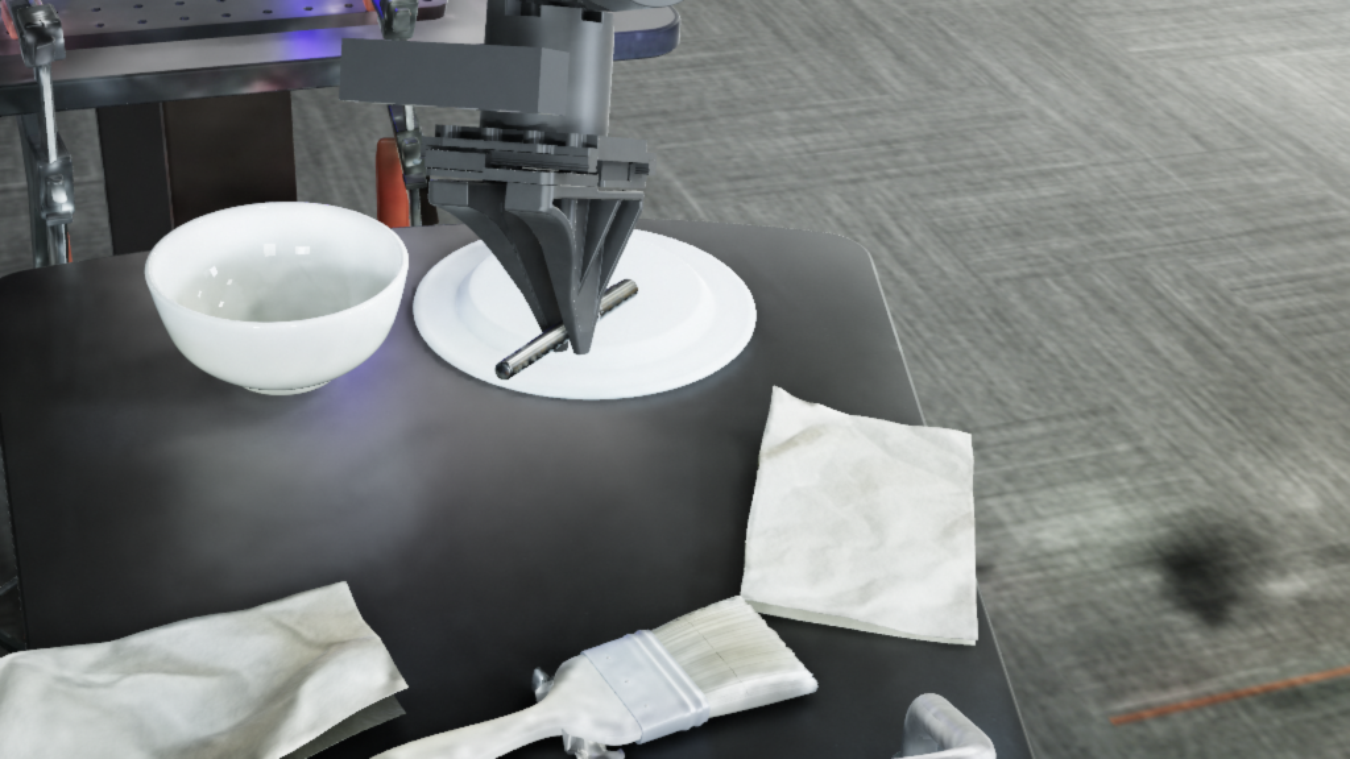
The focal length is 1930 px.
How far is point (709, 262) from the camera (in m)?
1.135
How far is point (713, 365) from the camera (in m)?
1.039
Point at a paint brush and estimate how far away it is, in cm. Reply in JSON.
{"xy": [589, 685], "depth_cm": 80.4}
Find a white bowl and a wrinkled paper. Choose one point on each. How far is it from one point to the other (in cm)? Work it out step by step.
White bowl: at (256, 326), depth ≈ 93.3 cm
Wrinkled paper: at (843, 513), depth ≈ 92.7 cm
Gap in the image plane ≈ 29.7 cm
Depth gap = 93.3 − 92.7 = 0.6 cm
Total distance = √(gap in the image plane² + depth gap²) = √(29.7² + 0.6²) = 29.7 cm
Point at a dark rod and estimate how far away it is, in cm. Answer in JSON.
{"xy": [554, 335], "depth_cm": 88.3}
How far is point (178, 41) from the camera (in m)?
1.181
